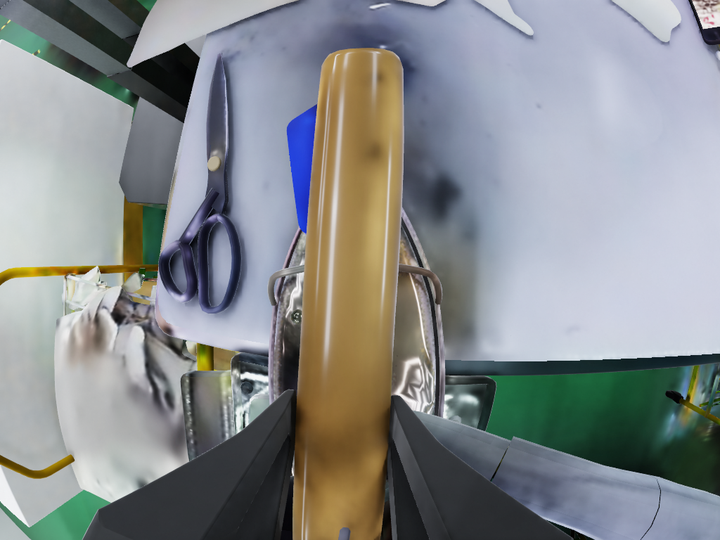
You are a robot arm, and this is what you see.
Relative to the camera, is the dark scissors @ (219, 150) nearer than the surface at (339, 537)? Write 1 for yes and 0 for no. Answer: 0
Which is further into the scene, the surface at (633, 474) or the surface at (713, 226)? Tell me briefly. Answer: That would be the surface at (713, 226).
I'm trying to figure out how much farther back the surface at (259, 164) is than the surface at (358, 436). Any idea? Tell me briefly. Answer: Around 16.2 centimetres deeper.
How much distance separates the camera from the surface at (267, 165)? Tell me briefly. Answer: Approximately 25.0 centimetres.
